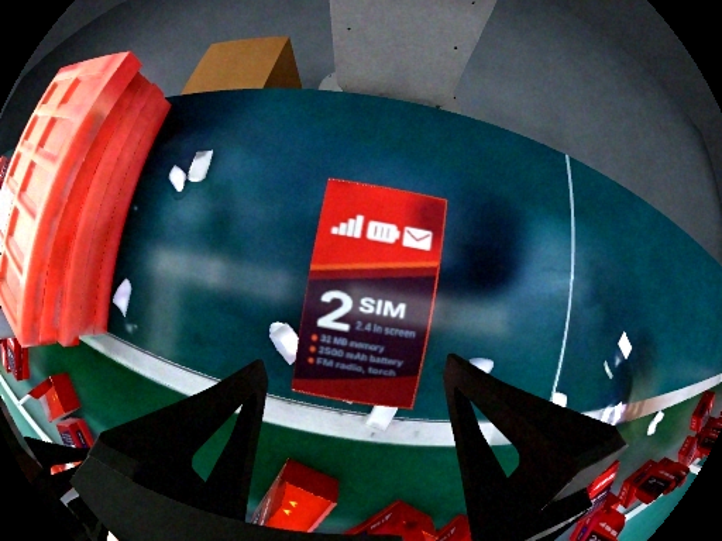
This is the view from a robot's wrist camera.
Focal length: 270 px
Between the red tray near (95,272) and the shut red box near (370,252), what's the distance?

42.2 cm

What depth would a depth sensor at the camera report for the red tray near (95,272)?

27.1 cm

What's the camera depth reading for the shut red box near (370,252)?

16.7 cm

Which has the larger depth value, the surface at (277,59) or the surface at (105,367)?

the surface at (277,59)

How much extra distance from the camera does the surface at (265,295) have compared with the surface at (391,257)?

15.3 cm

